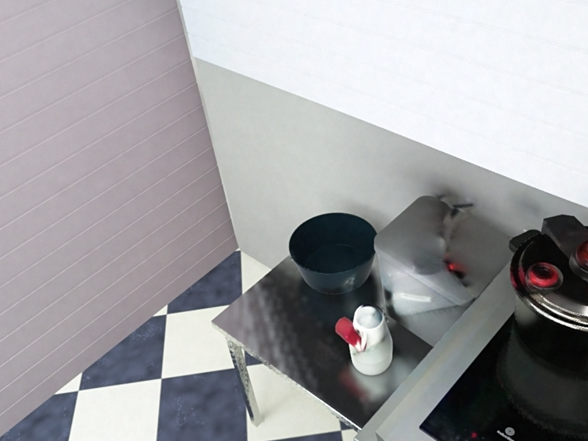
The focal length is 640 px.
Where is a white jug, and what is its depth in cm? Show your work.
Pixel: (373, 336)
Endpoints: (355, 313), (385, 370)
Apparent size = √((385 - 355)² + (370 - 313)²) = 64 px
Real size ≈ 18.3 cm
Distance = focal length · real size / apparent size = 640 · 18.3 / 64 = 183.0 cm
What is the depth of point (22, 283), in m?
2.266
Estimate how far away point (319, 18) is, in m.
1.813
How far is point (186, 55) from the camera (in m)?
2.413
